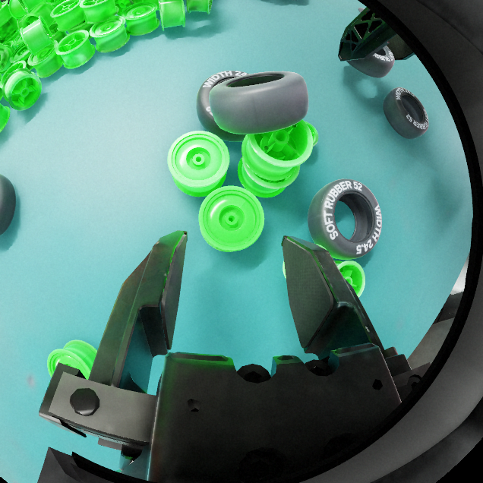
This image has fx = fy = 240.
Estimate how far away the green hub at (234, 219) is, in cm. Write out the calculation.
Physical span ≈ 3.3 cm
Opposite edges: (198, 219), (264, 219)
Span in the image = 264 − 198 = 66 px
Depth = focal length × physical span ÷ span in the image = 240 × 3.3 ÷ 66 = 12.0 cm
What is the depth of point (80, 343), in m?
0.118
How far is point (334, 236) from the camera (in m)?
0.121
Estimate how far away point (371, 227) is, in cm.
12.5
